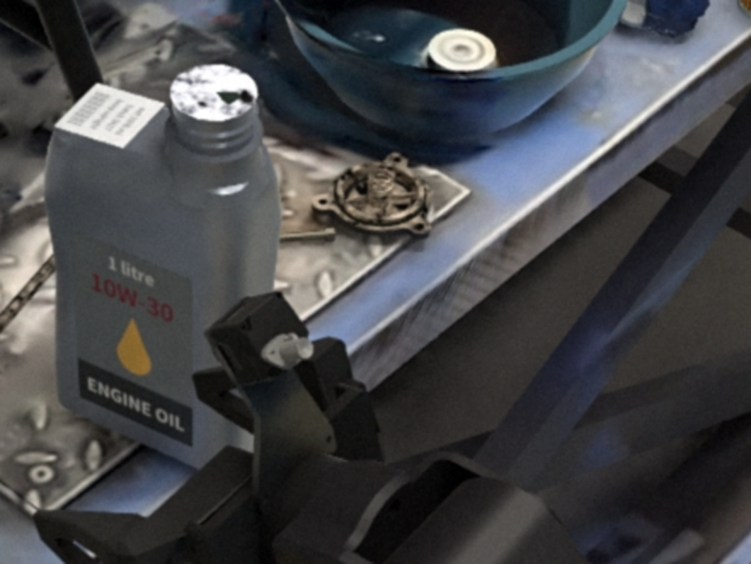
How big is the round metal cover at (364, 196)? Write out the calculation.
Real size ≈ 6.8 cm
Edges: (315, 196), (430, 196)
Apparent size = 430 - 315 = 115 px
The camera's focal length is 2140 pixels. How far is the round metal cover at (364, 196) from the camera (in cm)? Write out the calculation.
Distance = focal length × real size / apparent size = 2140 × 6.8 / 115 = 126.5 cm
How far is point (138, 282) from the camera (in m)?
1.044
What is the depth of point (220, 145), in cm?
97.1
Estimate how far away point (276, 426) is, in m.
0.811
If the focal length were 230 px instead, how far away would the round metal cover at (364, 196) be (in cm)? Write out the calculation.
Distance = focal length × real size / apparent size = 230 × 6.8 / 115 = 13.6 cm
